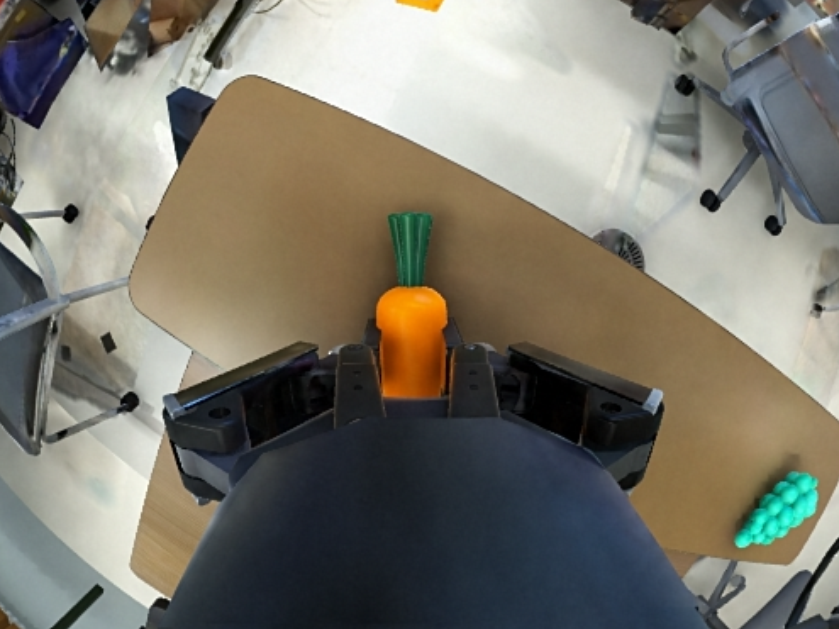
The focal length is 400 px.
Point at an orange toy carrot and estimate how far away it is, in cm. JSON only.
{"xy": [404, 341], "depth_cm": 15.6}
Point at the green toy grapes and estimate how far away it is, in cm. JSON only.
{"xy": [799, 489], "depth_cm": 15.6}
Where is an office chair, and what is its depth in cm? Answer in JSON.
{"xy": [817, 139], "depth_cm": 49.3}
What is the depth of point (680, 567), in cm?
31.0
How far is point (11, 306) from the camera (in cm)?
54.8
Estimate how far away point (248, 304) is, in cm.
18.9
